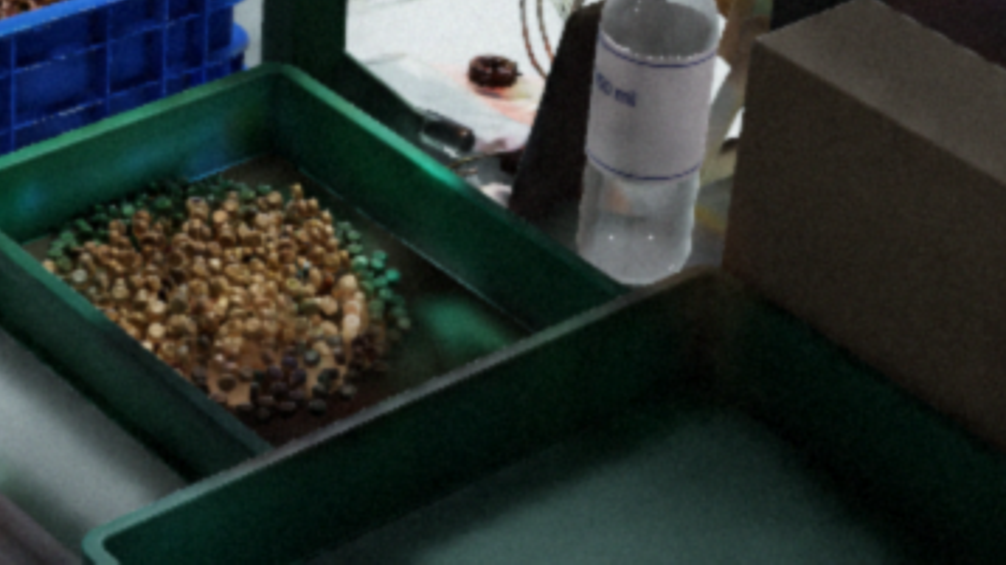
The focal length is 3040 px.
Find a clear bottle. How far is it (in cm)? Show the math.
Pixel: (656, 209)
Endpoints: (593, 87), (710, 101)
Size in the image = √((710 - 593)² + (101 - 87)²) = 118 px
True size ≈ 6.5 cm
Distance = focal length × true size / size in the image = 3040 × 6.5 / 118 = 167.5 cm
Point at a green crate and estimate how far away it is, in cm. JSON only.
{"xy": [414, 181], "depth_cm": 171.8}
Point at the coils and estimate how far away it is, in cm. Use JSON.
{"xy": [237, 341], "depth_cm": 161.1}
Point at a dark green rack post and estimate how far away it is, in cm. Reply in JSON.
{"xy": [310, 23], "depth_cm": 182.7}
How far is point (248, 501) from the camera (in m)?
1.26
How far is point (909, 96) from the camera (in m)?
1.33
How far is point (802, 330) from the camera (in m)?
1.39
